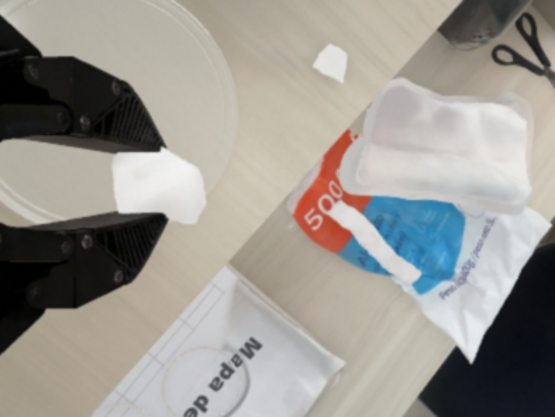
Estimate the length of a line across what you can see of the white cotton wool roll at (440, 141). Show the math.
Physical span ≈ 14.4 cm
Edge pixels: (433, 199), (447, 95)
Span in pixels = √((447 - 433)² + (199 - 95)²) = 105 px
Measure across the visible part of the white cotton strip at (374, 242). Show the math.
Physical span ≈ 14.6 cm
Edge pixels: (335, 204), (414, 281)
Span in pixels = √((414 - 335)² + (281 - 204)²) = 110 px
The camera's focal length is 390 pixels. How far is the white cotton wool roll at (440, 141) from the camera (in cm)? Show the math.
Distance from the camera = focal length × physical span / span in pixels = 390 × 14.4 / 105 = 53.5 cm
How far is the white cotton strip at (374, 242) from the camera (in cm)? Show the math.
Distance from the camera = focal length × physical span / span in pixels = 390 × 14.6 / 110 = 51.8 cm
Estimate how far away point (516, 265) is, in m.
0.560
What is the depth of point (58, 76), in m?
0.114
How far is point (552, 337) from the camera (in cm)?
62.3
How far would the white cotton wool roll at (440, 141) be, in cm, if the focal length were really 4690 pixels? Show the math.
Distance from the camera = focal length × physical span / span in pixels = 4690 × 14.4 / 105 = 643.2 cm
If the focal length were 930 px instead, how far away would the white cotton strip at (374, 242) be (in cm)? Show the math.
Distance from the camera = focal length × physical span / span in pixels = 930 × 14.6 / 110 = 123.4 cm
